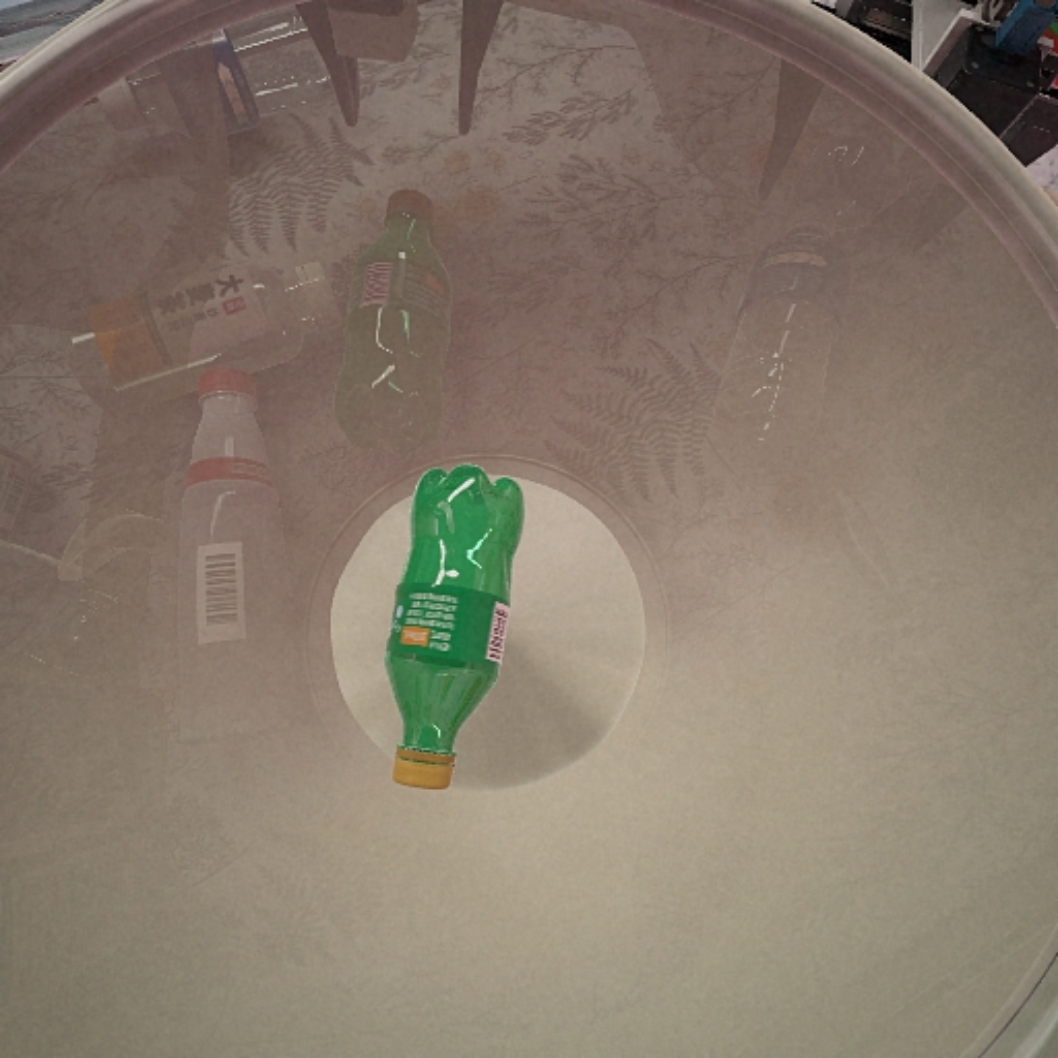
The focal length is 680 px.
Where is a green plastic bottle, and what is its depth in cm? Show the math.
Pixel: (459, 592)
Edge pixels: (426, 751), (476, 465)
Apparent size = sqrt((476 - 426)**2 + (751 - 465)**2) = 290 px
True size ~ 14.4 cm
Distance from the camera = focal length * true size / apparent size = 680 * 14.4 / 290 = 33.8 cm
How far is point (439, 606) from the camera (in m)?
0.329
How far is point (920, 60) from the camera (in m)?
0.291
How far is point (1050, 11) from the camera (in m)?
0.246
